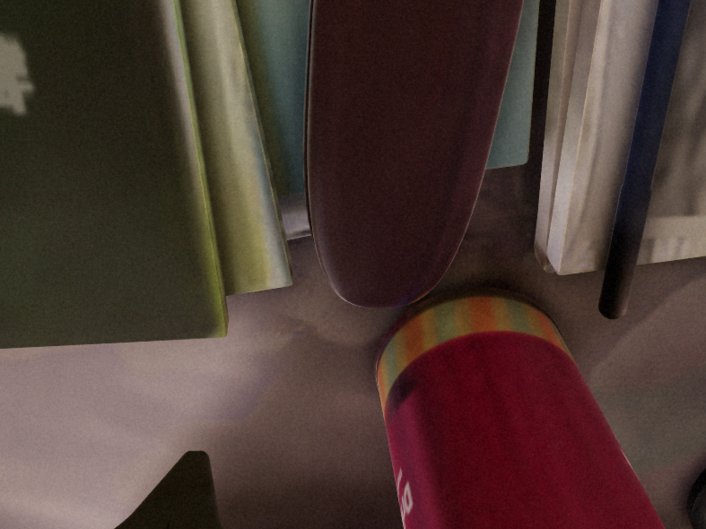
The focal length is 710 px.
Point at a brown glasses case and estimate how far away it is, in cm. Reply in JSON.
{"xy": [437, 23], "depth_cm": 18.5}
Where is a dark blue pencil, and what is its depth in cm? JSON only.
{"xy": [658, 91], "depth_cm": 20.1}
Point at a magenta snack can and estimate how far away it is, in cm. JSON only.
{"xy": [497, 491], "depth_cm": 20.6}
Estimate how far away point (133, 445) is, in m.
0.329
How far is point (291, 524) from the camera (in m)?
0.359
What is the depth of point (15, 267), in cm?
23.3
